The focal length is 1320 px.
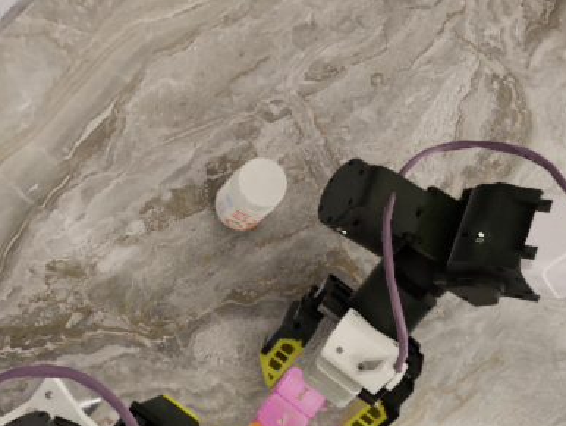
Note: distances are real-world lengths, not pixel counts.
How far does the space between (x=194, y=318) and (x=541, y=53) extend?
0.433m

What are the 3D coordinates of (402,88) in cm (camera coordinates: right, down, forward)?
(11.0, -11.4, 121.3)

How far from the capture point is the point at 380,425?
1.058 metres

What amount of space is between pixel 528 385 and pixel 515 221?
287 millimetres

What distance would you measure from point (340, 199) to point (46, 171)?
0.871 feet

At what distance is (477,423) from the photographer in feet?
3.787

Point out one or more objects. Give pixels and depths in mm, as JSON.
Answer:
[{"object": "white bottle cap", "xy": [251, 184], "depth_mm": 1062}, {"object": "white pill bottle", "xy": [229, 215], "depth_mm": 1107}]

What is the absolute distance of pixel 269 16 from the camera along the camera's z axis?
119.3 cm

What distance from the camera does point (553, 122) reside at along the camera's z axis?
124.9 cm

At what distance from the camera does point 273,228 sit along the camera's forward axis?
114.6cm

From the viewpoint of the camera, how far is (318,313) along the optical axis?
1055mm

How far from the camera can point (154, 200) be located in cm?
112.3

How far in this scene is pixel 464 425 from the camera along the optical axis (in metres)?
1.150

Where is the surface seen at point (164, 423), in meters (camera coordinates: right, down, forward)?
(-0.081, 0.145, 0.907)

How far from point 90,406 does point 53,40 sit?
358 millimetres
